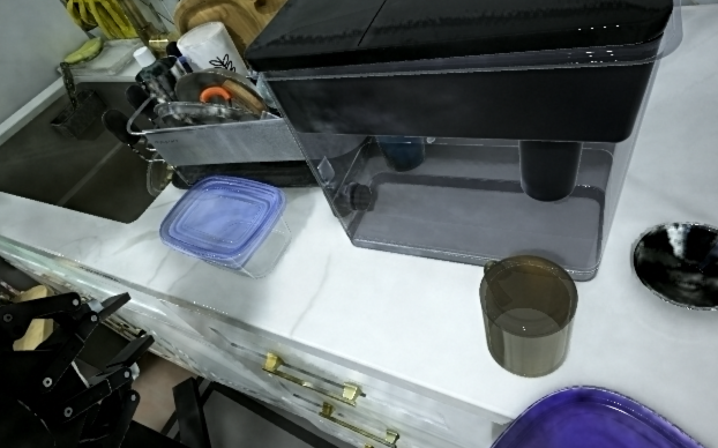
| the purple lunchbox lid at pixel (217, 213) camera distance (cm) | 52 |
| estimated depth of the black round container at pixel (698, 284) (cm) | 37 |
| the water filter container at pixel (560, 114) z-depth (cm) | 27 |
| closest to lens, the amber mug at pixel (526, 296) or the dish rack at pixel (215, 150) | amber mug |
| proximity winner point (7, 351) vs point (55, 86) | point (7, 351) |
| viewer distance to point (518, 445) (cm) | 34 |
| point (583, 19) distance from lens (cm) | 23 |
